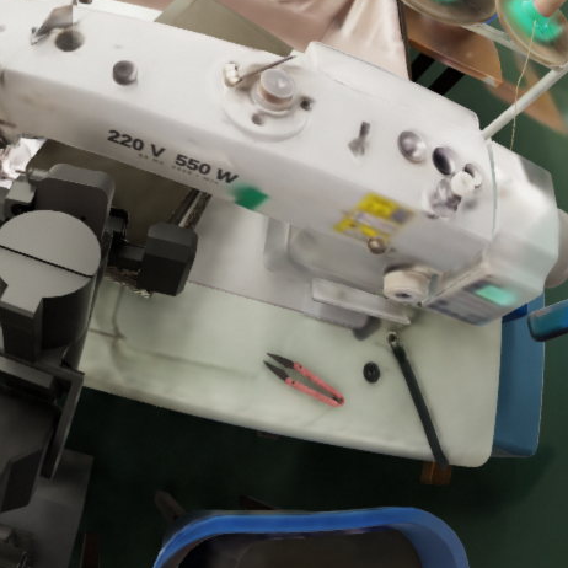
(1) What distance separates the thread stand @ (534, 43) from the camera? A rough figure will do.
Solution: 0.44 m
(2) what depth is point (466, 219) at
A rough figure will do.
Solution: 0.38 m
(3) Which is at a greater distance from the camera, point (417, 445) or point (247, 121)?
Solution: Point (417, 445)
